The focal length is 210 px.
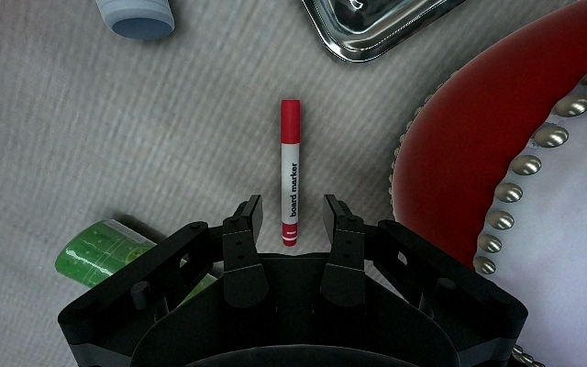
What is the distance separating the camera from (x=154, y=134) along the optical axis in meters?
0.20

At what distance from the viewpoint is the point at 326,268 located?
0.07 meters

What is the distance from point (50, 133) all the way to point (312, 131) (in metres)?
0.24

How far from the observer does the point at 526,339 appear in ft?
0.37

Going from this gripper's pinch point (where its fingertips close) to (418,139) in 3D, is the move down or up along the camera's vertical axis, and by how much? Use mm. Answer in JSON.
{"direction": "up", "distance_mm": 49}

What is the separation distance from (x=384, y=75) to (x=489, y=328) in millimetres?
186

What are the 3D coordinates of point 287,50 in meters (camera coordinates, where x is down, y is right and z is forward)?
(-0.112, -0.005, 0.179)

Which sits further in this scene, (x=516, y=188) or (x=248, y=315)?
(x=516, y=188)

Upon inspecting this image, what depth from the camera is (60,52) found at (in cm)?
17.8

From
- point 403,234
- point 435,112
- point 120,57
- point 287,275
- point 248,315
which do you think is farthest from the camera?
point 120,57

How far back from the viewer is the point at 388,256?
4.20 inches

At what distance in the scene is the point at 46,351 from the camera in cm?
28.5

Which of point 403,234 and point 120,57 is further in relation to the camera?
point 120,57

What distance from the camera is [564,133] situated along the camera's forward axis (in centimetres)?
8.2

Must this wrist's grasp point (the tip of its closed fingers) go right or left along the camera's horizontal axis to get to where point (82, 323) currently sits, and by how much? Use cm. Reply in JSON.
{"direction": "left", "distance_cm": 5.7}

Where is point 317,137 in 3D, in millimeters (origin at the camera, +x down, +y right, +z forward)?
(-44, 23, 202)

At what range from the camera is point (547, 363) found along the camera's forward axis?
0.401 feet

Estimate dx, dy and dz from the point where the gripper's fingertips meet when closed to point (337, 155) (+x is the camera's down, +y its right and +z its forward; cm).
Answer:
(-4.6, 4.4, 5.4)

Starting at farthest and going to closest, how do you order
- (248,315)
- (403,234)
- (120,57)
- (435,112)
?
(120,57), (435,112), (403,234), (248,315)

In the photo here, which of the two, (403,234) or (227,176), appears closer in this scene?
(403,234)

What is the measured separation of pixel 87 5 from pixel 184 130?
114 mm

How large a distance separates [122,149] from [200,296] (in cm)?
20.3

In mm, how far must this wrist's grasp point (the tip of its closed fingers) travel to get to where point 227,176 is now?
92

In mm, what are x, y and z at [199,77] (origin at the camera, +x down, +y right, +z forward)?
(-92, -82, 185)

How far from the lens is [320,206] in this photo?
0.23m

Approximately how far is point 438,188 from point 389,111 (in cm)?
9.9

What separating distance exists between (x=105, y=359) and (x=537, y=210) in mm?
164
